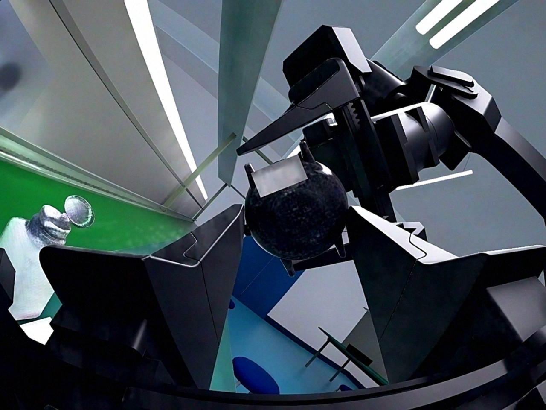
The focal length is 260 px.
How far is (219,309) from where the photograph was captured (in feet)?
0.252

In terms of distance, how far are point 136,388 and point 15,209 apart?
417mm

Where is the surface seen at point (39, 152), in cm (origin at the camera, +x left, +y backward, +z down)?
(46.3, -36.3, -10.3)

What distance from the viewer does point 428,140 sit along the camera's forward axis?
0.174m

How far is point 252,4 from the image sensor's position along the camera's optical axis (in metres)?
0.725

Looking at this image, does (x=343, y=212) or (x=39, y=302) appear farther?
(x=39, y=302)

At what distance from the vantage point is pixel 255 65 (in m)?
1.038

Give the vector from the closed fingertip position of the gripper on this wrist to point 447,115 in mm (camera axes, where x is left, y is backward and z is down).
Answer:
(-158, -89, -90)

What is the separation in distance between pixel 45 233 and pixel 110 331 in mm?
176

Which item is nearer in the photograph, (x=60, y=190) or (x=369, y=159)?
(x=369, y=159)

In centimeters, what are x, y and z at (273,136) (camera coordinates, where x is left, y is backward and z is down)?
(0.0, -13.0, -3.5)

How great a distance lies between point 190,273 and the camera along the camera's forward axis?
0.054 m

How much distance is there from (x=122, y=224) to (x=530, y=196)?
0.903 meters

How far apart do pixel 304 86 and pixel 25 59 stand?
478mm

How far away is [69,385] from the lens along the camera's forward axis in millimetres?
33

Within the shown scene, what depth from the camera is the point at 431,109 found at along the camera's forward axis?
7.67 inches

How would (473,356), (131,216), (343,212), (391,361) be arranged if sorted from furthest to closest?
1. (131,216)
2. (343,212)
3. (391,361)
4. (473,356)

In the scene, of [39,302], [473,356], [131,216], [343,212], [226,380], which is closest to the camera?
[473,356]

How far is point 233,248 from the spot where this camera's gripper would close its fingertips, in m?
0.033

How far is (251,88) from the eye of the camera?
123.0cm

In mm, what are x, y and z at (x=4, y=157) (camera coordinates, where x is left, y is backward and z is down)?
(472, -278, -83)

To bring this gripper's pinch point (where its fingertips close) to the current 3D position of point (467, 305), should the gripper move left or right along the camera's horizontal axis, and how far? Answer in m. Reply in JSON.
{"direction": "right", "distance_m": 0.033}

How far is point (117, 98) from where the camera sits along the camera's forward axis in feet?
1.728

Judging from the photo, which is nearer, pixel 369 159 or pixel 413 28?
pixel 369 159

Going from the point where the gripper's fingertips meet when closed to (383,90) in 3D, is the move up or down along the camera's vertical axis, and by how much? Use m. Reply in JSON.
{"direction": "up", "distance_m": 0.112}

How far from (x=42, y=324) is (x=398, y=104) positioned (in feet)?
1.285

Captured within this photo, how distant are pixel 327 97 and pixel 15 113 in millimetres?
526
